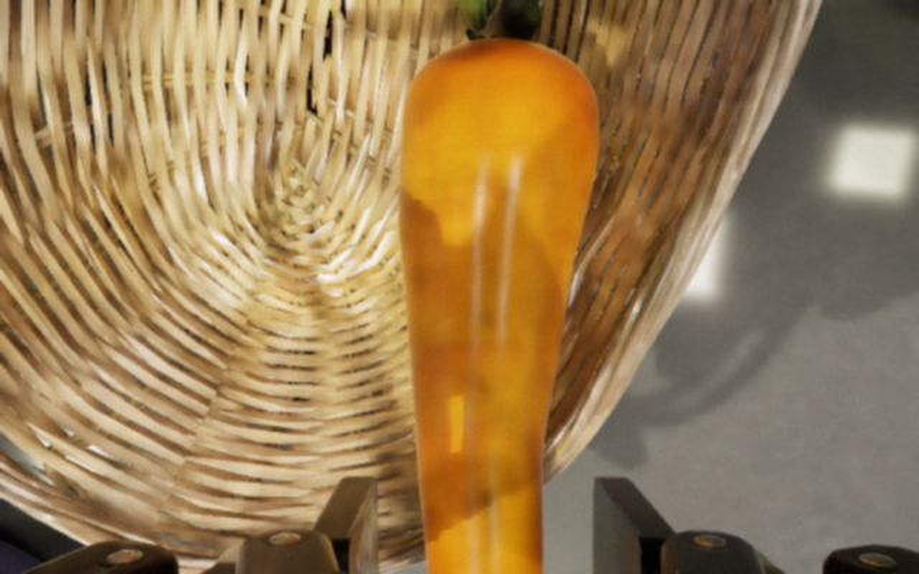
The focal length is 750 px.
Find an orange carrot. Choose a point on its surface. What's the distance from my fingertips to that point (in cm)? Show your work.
Where the fingertips would meet: at (485, 527), depth ~ 14.3 cm
Orange carrot: at (501, 280), depth ~ 13.1 cm
Ahead = object depth - fingertip depth = 13.1 - 14.3 = -1.2 cm
Right of the fingertips ~ 0.2 cm
Down from the fingertips ~ -4.7 cm
Total distance = sqrt(ahead**2 + right**2 + down**2) = sqrt((-1.2)**2 + 0.2**2 + (-4.7)**2) = 4.9 cm
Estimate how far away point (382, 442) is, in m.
0.175
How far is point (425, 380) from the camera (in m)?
0.136
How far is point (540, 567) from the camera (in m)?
0.136
